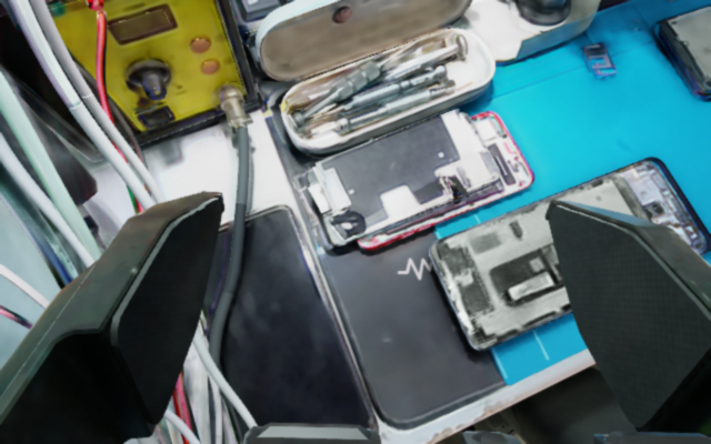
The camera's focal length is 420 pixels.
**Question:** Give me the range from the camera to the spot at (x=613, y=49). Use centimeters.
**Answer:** Around 34.7 centimeters.

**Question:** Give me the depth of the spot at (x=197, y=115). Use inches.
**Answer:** Around 12.0 inches.

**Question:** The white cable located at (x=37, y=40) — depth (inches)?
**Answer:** Around 3.7 inches.

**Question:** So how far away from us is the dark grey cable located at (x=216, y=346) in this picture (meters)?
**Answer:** Around 0.254 meters.

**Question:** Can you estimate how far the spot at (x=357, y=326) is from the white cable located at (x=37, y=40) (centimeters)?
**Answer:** Around 22.6 centimeters.

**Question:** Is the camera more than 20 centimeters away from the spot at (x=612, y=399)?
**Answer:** Yes.

